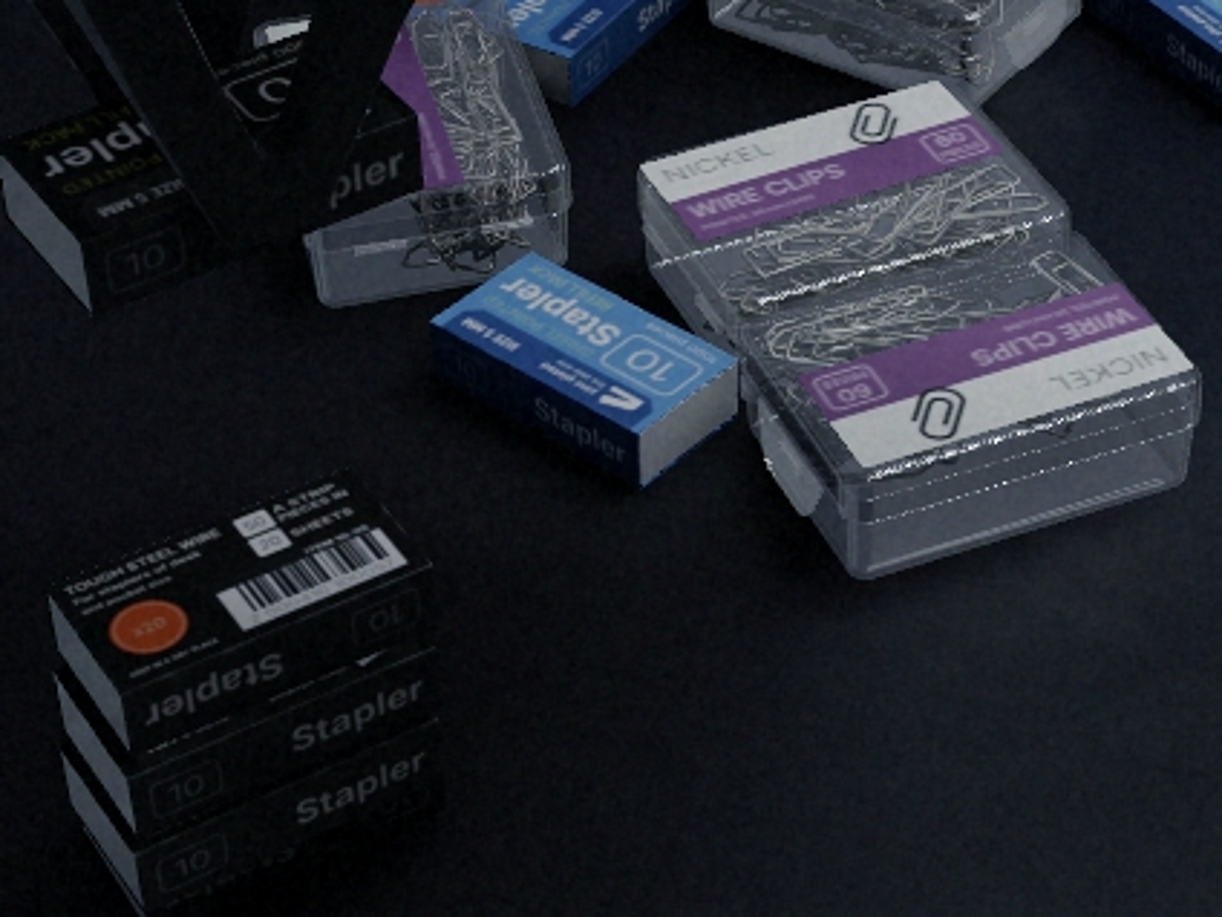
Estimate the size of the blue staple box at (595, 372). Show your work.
Actual size ≈ 5.3 cm
Endpoints: (463, 299), (708, 435)
Size in the image = √((708 - 463)² + (435 - 299)²) = 280 px
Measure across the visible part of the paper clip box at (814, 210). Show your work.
Actual size ≈ 7.1 cm
Endpoints: (654, 274), (1005, 136)
Size in the image = √((1005 - 654)² + (274 - 136)²) = 377 px
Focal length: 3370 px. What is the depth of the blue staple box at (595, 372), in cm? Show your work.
Depth = focal length × actual size / size in the image = 3370 × 5.3 / 280 = 63.8 cm
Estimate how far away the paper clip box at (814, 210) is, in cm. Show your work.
Depth = focal length × actual size / size in the image = 3370 × 7.1 / 377 = 63.5 cm
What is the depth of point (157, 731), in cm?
48.6
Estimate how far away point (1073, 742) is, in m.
0.542
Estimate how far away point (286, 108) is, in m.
0.442
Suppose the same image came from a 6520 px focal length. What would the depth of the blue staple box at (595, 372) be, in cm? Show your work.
Depth = focal length × actual size / size in the image = 6520 × 5.3 / 280 = 123.4 cm
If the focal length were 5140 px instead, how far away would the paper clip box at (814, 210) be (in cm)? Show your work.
Depth = focal length × actual size / size in the image = 5140 × 7.1 / 377 = 96.8 cm
